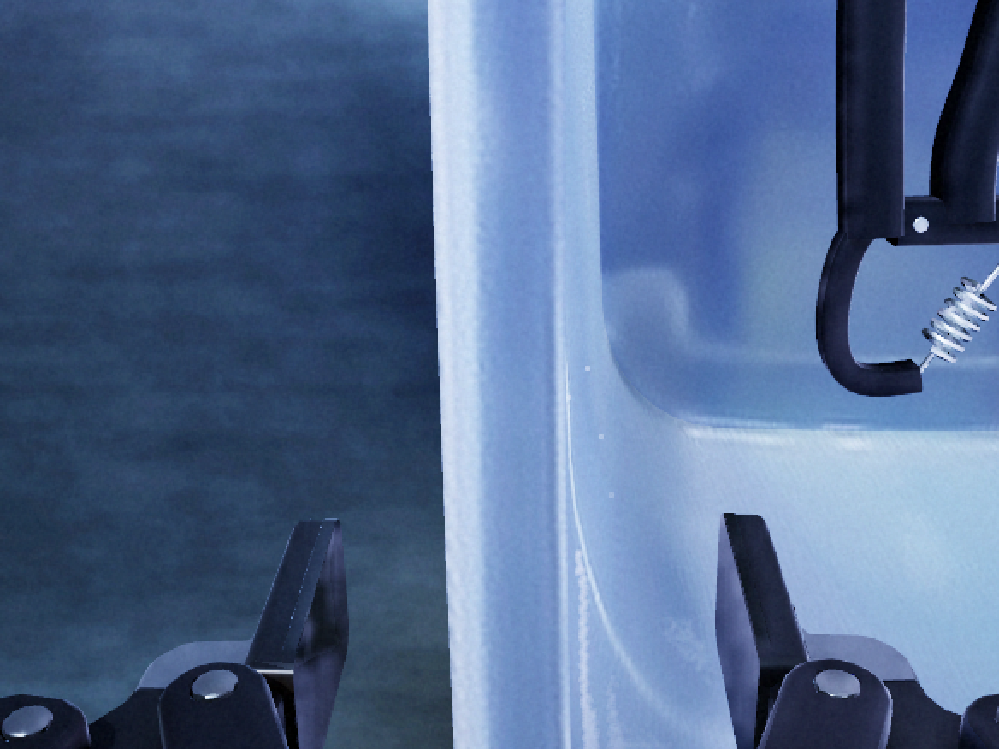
The arm's lateral step to align the jaws with the spot at pixel column 608, row 636 is 0.5 in right.
For the fingertips to be even with the spot at pixel column 608, row 636, the arm must advance 1.2 in.
